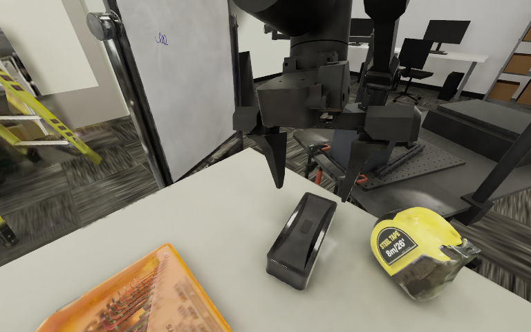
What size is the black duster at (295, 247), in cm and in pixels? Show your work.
Physical size ≈ 12.4 cm
Edges: (282, 281), (316, 195)
Apparent size = √((316 - 282)² + (281 - 195)²) = 92 px
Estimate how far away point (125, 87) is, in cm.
63.3
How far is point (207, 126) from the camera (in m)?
1.042
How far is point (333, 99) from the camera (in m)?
0.148
